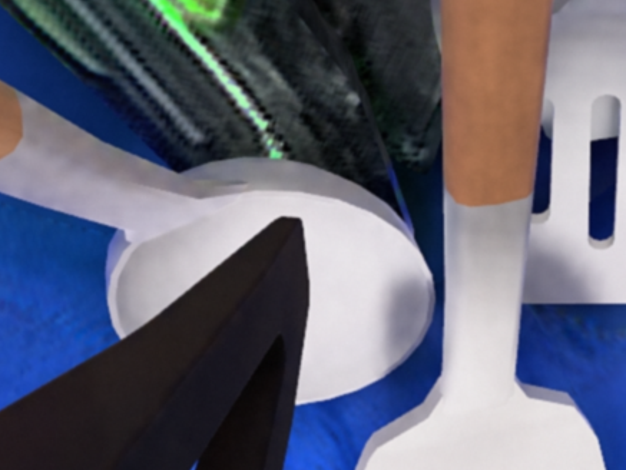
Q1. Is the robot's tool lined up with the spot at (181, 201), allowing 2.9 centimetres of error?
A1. No

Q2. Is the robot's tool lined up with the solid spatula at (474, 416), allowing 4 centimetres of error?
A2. No

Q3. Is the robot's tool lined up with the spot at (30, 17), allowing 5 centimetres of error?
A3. No

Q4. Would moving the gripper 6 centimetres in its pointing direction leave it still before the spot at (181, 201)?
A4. No

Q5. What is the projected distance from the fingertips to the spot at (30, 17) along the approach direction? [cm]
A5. 5.8 centimetres

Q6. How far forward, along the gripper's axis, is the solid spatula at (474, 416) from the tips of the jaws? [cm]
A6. 2.6 centimetres

